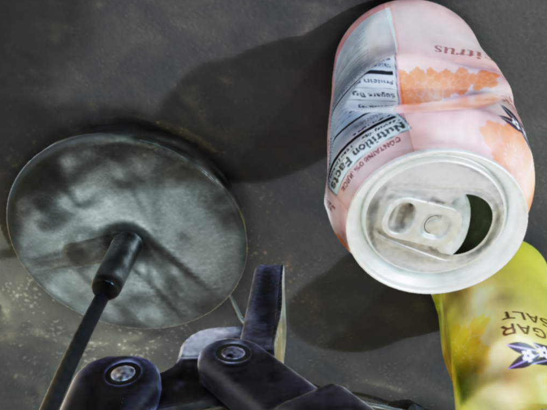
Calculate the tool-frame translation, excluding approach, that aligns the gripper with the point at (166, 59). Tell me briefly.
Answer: The gripper should go 10.5 centimeters left and 3.9 centimeters up.
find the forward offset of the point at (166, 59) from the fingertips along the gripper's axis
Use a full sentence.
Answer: Measured along the approach axis, the fingertips are short of the point at (166, 59) by 13.8 centimeters.
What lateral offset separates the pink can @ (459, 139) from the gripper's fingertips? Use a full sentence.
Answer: The TCP must translate sideways to align with the pink can @ (459, 139), by 0.5 centimeters right.
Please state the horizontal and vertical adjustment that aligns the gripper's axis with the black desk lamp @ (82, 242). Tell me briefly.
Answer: Go 15.6 centimeters left and 5.3 centimeters down.
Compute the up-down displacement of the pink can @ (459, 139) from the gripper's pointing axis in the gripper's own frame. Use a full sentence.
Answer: For the arm to point straight at the pink can @ (459, 139), its up/down shift in the gripper's own frame is 3.2 centimeters up.
